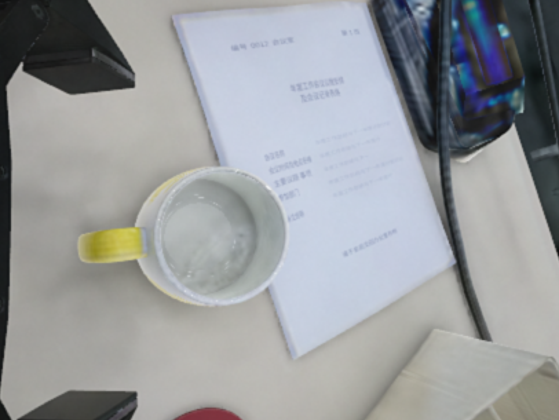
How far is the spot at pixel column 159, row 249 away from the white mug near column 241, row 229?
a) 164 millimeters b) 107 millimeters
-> b
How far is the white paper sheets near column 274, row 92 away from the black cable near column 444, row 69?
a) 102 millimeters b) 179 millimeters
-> b
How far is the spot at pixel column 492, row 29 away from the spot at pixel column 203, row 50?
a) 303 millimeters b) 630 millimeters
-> a
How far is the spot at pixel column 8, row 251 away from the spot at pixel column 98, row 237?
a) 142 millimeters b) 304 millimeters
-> a
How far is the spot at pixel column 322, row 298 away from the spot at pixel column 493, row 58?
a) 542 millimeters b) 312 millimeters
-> b
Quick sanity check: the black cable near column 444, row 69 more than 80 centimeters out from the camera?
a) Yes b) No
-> b
